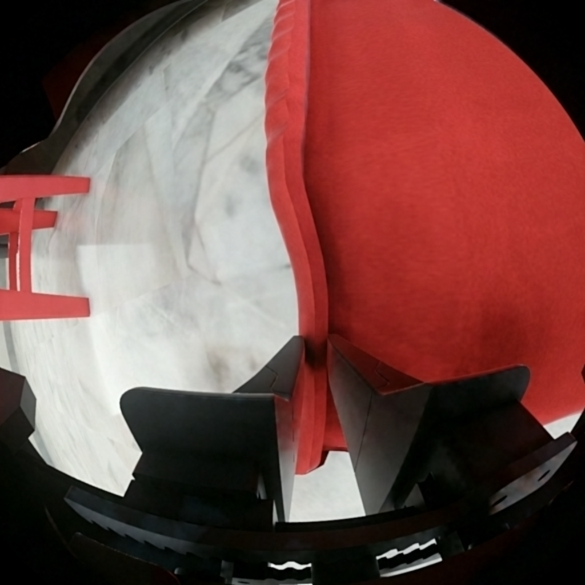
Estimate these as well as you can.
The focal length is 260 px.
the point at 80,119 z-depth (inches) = 14
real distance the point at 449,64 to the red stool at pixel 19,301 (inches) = 25
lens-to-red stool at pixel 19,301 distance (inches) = 12
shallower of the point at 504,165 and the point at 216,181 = point at 504,165
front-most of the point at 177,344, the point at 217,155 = point at 217,155
